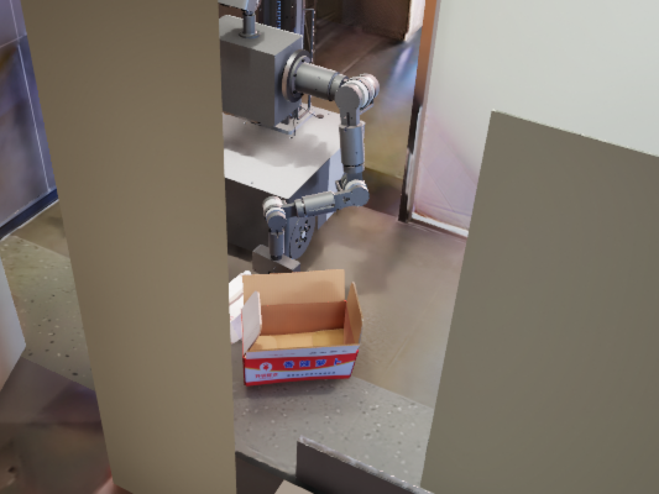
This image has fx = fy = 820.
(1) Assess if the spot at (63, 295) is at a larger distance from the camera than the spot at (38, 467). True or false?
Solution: true
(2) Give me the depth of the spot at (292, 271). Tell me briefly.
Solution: Its depth is about 8.3 ft.
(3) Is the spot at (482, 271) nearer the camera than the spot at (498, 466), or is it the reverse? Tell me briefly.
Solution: Closer: the spot at (482, 271)
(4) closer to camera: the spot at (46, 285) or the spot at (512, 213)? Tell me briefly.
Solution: Going with the spot at (512, 213).
